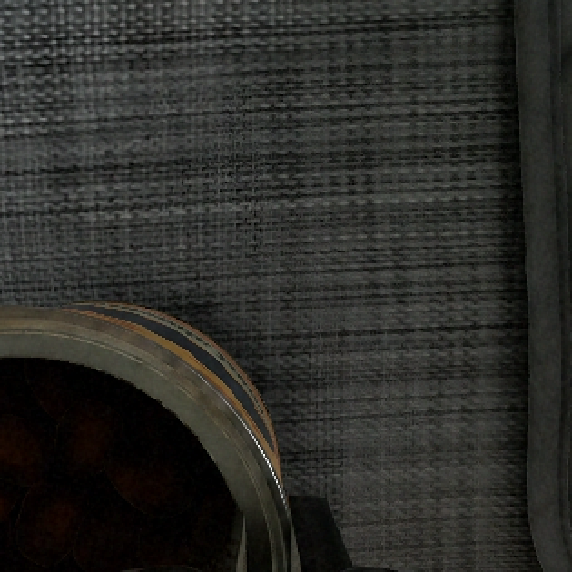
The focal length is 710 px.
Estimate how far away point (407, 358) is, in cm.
18.1
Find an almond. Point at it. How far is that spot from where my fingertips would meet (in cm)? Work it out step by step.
Where the fingertips would meet: at (265, 551), depth: about 12.4 cm
Almond: at (80, 424), depth: about 13.2 cm
Forward = object depth - fingertip depth = 13.2 - 12.4 = 0.8 cm
Right of the fingertips: about -3.4 cm
Down from the fingertips: about -2.2 cm
Straight-line distance = sqrt(forward^2 + right^2 + down^2) = sqrt(0.8^2 + (-3.4)^2 + (-2.2)^2) = 4.1 cm
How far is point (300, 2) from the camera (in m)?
0.17
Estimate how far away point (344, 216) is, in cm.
17.6
